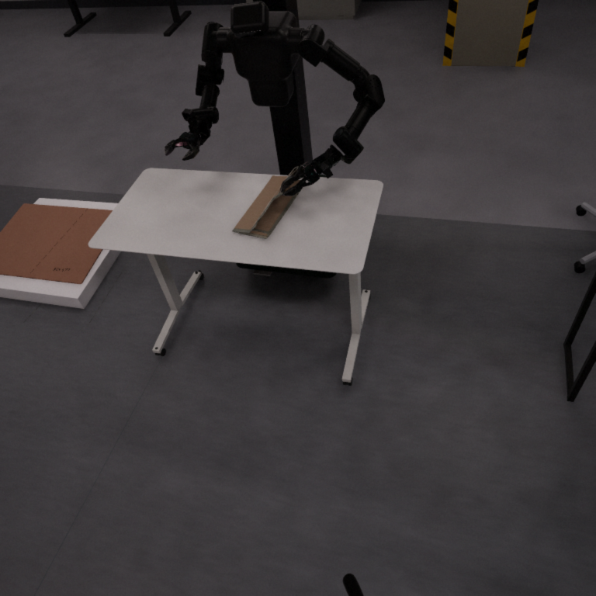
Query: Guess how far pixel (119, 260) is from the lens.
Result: ~3.36 m
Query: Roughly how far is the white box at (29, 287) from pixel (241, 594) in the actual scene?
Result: ~2.17 m
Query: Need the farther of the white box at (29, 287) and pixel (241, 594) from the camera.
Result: the white box at (29, 287)
